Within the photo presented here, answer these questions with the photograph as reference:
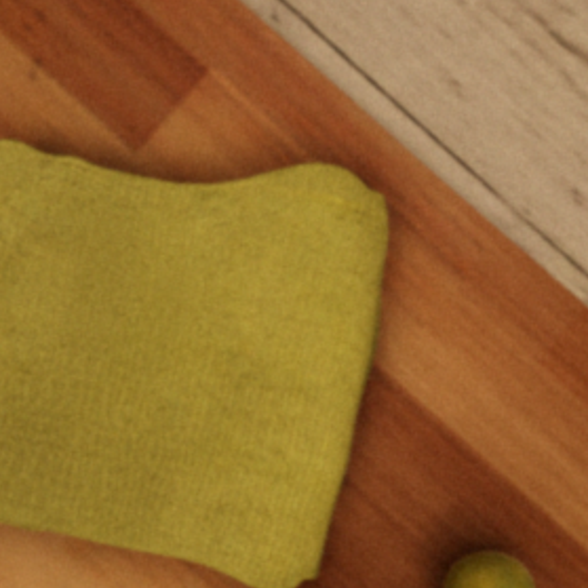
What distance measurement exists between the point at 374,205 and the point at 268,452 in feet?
0.216

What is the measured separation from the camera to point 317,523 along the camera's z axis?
17.9 cm

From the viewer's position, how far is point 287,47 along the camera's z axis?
0.630 feet

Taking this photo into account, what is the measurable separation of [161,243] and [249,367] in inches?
1.47

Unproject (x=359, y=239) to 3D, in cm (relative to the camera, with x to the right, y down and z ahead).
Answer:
(1.5, -1.3, 18.0)

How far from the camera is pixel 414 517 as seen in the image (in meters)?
0.196

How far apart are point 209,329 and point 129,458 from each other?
37 mm

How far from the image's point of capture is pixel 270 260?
17.6 cm

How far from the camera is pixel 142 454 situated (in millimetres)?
168

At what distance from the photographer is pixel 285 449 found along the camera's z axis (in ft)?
0.575

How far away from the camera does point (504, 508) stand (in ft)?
0.663

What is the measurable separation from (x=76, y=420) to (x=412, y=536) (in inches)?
3.72

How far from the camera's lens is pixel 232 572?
17.2 centimetres

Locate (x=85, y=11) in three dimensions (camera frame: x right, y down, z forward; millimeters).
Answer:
(-54, -72, 179)
